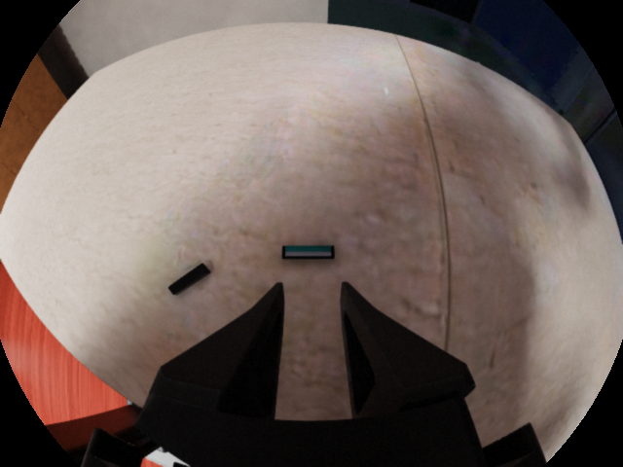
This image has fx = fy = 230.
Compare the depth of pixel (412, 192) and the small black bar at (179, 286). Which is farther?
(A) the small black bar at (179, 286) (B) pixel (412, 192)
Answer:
(B)
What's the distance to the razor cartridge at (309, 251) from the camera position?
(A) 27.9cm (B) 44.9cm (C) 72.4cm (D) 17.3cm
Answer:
(D)
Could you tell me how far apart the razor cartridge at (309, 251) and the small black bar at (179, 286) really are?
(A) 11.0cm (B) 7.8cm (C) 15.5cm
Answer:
(A)
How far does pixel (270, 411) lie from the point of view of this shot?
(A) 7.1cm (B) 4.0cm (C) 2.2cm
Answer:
(A)
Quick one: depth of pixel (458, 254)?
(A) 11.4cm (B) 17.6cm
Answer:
(B)
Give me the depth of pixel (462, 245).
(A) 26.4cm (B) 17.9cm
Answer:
(B)
